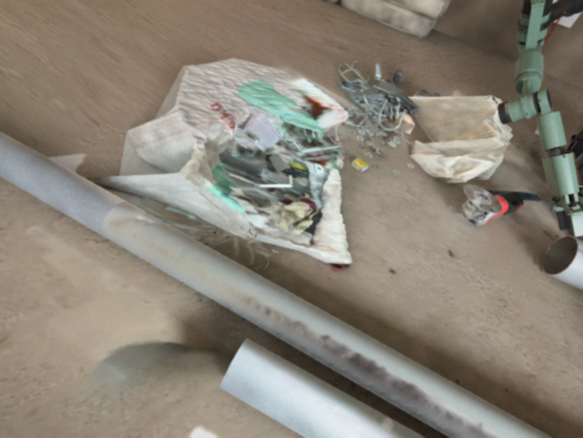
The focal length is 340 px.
Which one is closer to the lens, point <325, 318> or the angle grinder near <485, 207>, in this image? Reply in plain English.
Point <325, 318>, by the look of it.
Distance from the angle grinder near <485, 207> to the long grey pipe near <302, 411>? Reply in plain English.
Around 70.6 cm.
How far into the scene is the long grey pipe near <302, 411>, counting from the camera? Reply in plain English.
The camera is 45.7 cm from the long grey pipe near <302, 411>.
Let me know the depth of point <388, 320>. Reply in plain English.
Somewhere near 67.7 cm.
What depth would a depth sensor at the camera report for the green plastic sheet near <270, 96>? Reply in plain English.
97.3 cm from the camera.
distance from camera to the beige sack near <452, 134>? Reply in plain English.
Around 123.2 cm.
Of point <443, 84> and point <290, 126>, which is a longer way from the camera? Reply in plain English.
Point <443, 84> is the farther one.
Report the depth value at point <209, 123>. Reply in plain English.
Its depth is about 80.4 cm.
